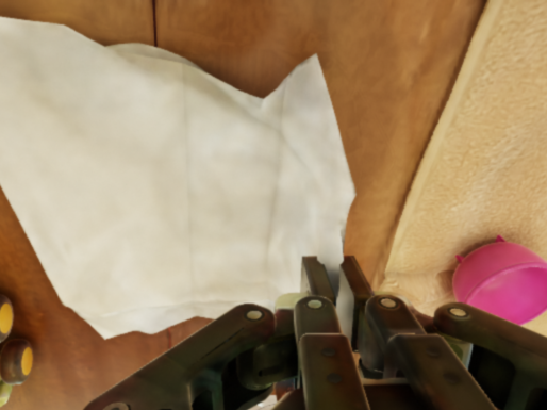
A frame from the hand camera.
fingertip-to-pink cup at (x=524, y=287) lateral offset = right 0.149 meters
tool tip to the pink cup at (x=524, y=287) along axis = 0.096 meters
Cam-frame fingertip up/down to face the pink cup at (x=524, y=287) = down
